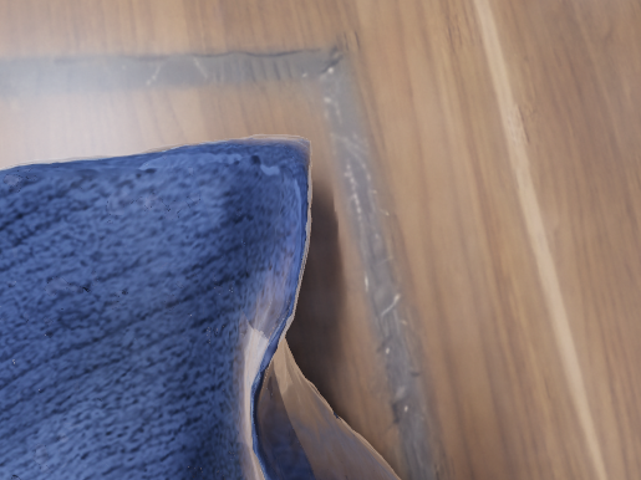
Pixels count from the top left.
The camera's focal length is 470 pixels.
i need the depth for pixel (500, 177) Looks like 256 mm.
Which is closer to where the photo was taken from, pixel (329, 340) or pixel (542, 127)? Pixel (329, 340), I think.
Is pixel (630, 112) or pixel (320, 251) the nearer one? Pixel (320, 251) sits closer.
